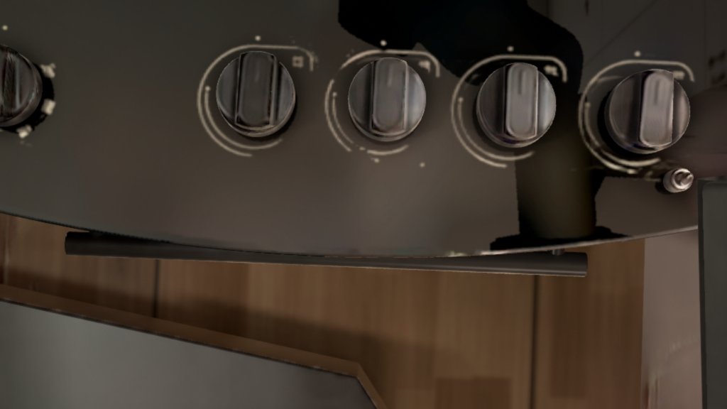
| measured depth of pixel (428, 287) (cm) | 154 |
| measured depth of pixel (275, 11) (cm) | 69 |
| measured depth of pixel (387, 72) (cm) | 65 |
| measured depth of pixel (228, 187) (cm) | 68 |
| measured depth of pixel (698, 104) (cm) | 69 |
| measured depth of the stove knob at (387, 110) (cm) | 65 |
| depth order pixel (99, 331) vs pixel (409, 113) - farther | pixel (99, 331) |
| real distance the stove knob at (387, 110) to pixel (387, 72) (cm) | 2 |
